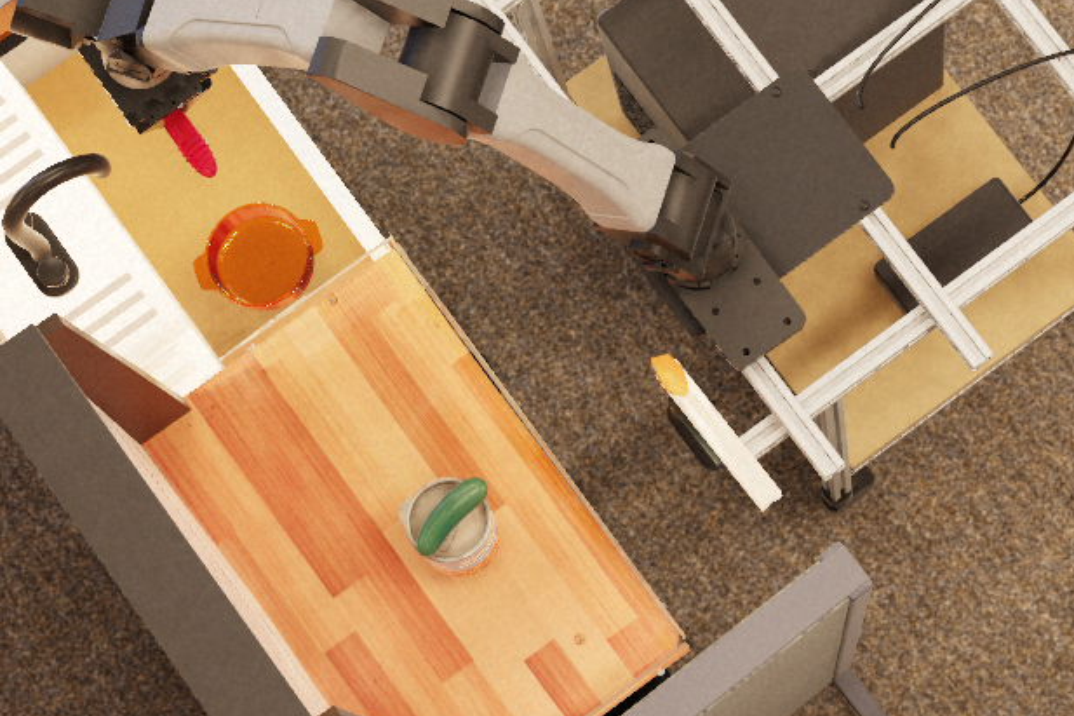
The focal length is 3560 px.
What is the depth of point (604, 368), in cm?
331.8
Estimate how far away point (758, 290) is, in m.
2.78
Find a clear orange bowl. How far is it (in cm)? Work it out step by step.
Position in the image: (267, 258)
Edge pixels: (210, 235), (311, 277)
Size in pixels = sqrt((311 - 210)^2 + (277 - 235)^2) = 109 px
Real size: about 8.8 cm
Distance from the camera = focal length * real size / size in pixels = 3560 * 8.8 / 109 = 287.4 cm
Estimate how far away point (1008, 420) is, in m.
3.30
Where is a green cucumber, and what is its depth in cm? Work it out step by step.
Position in the image: (460, 493)
Edge pixels: (417, 548), (482, 479)
Size in pixels = sqrt((482 - 417)^2 + (548 - 479)^2) = 95 px
Real size: about 7.0 cm
Distance from the camera = focal length * real size / size in pixels = 3560 * 7.0 / 95 = 262.3 cm
